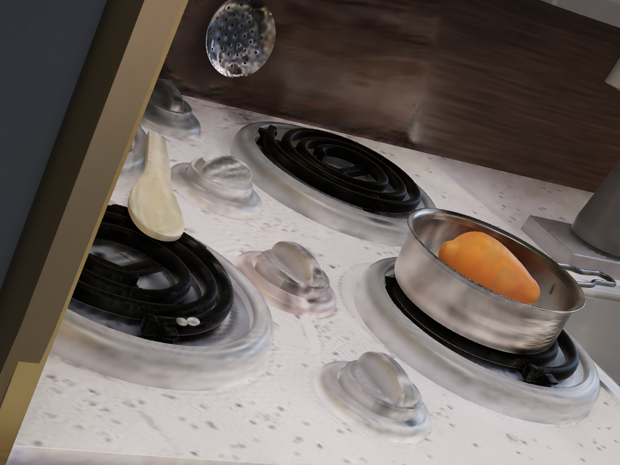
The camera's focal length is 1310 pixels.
Prompt: What is the direct line distance between the metal skimmer at (257,44) and the stove knob at (402,399)? Round it.
Response: Roughly 0.35m.

Prompt: Give the depth of the metal skimmer at (257,44) relative to the camera. Round it.
Response: Roughly 0.83m.

Prompt: I need to know which of the stainless steel pan at (482,321) and pixel (132,442) is farther from the camera.
Response: The stainless steel pan at (482,321).

Prompt: Let me know the depth of the stove knob at (402,399). Round it.
Response: Roughly 0.55m.

Prompt: Estimate the distance from the camera to the wooden spoon at (156,210). Round it.
Response: Roughly 0.60m.

Prompt: Would pixel (340,437) be farther from the viewpoint than pixel (529,256)?
Response: No.

Prompt: Compute the depth of pixel (275,246) in camera coordinates. Round it.
Response: Roughly 0.64m.

Prompt: Say the depth of pixel (321,366). Round it.
Response: Roughly 0.58m.

